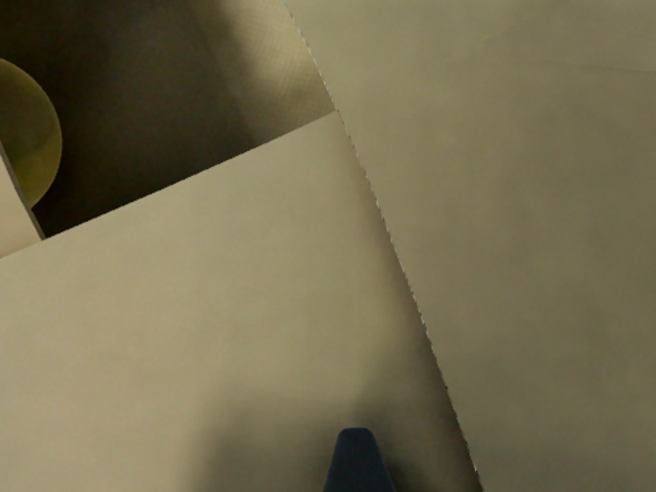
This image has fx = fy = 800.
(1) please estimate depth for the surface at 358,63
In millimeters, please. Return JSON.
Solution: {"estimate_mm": 139}
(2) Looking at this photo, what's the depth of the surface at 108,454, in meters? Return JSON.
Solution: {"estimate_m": 0.131}
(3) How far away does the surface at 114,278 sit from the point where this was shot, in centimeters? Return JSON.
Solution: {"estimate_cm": 13.5}
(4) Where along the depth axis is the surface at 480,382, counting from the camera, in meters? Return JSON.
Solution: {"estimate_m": 0.126}
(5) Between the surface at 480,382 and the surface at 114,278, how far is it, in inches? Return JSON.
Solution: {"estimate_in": 2.5}
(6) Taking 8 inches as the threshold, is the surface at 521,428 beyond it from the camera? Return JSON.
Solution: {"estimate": false}
